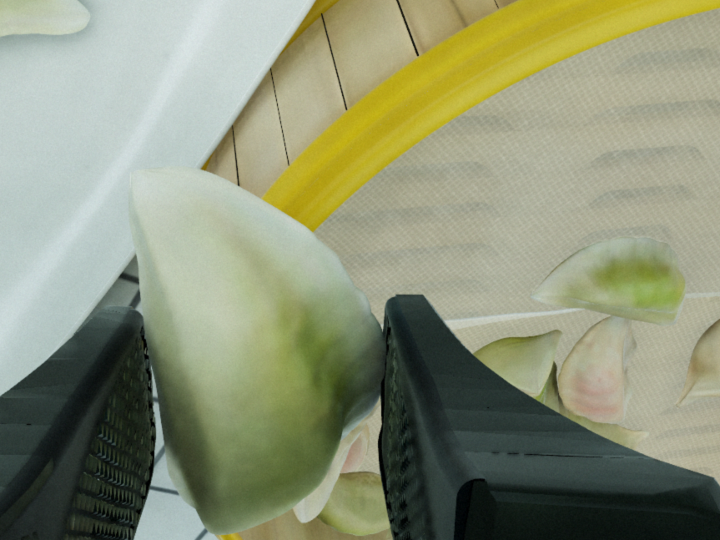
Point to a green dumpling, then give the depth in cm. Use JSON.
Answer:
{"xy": [300, 370], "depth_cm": 12.1}

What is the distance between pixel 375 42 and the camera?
0.658 ft

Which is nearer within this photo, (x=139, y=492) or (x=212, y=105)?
(x=139, y=492)

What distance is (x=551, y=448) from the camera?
0.086 meters

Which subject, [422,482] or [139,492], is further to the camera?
[139,492]

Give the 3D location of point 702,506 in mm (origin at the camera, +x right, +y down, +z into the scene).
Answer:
(26, 18, 72)

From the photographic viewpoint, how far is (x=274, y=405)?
0.377 feet

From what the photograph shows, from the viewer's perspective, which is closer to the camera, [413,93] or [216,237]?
[216,237]

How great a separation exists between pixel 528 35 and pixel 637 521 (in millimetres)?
121

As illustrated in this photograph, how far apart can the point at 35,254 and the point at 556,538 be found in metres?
0.220

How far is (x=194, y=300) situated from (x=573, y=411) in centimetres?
21.8

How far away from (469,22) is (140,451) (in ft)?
0.350

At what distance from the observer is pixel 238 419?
4.43 inches

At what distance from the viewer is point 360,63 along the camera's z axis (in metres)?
0.200

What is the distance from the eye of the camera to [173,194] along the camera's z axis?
0.395 ft

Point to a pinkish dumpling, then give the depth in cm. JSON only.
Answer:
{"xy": [606, 386], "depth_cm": 28.8}

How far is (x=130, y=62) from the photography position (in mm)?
232

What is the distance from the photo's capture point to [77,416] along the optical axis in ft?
0.329

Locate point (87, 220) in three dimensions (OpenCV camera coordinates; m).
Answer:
(-0.075, -0.014, 0.256)
